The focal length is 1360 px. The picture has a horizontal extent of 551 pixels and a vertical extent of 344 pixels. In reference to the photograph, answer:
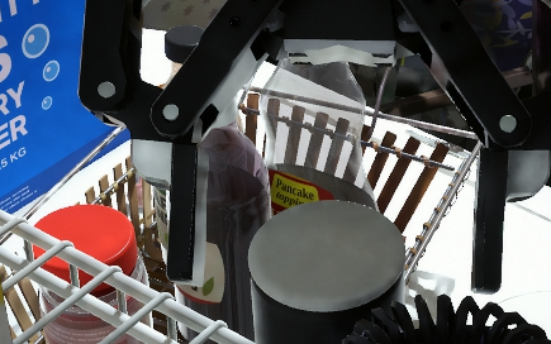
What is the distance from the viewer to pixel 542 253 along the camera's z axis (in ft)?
3.220

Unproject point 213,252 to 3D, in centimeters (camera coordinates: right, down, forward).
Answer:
(-3.9, 5.0, 84.8)

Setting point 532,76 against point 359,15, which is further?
point 532,76

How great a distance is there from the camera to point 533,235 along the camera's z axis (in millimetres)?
999

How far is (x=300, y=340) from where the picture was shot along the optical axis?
0.352m

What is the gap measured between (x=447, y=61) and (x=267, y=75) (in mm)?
933

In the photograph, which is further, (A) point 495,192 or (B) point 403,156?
(B) point 403,156

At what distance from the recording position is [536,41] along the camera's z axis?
6.644ft

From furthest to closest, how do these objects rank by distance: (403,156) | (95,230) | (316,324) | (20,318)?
1. (403,156)
2. (20,318)
3. (95,230)
4. (316,324)

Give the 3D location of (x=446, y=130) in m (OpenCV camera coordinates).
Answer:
(0.118, -0.029, 0.947)

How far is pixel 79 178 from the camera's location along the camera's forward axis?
3.531ft

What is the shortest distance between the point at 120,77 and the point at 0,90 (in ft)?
2.073

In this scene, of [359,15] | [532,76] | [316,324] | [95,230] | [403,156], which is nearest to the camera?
[316,324]

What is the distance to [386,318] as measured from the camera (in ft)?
1.076

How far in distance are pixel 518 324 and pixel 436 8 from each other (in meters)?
0.087

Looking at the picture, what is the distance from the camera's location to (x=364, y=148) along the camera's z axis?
971 millimetres

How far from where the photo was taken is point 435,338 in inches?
13.17

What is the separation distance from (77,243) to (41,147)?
255 mm

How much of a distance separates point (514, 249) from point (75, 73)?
354 mm

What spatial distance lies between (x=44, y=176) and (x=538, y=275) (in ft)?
1.251

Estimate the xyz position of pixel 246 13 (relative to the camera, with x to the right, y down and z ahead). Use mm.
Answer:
(-8, -43, 364)

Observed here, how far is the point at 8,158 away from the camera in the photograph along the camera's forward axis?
3.324 ft

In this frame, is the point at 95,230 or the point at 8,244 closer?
the point at 95,230
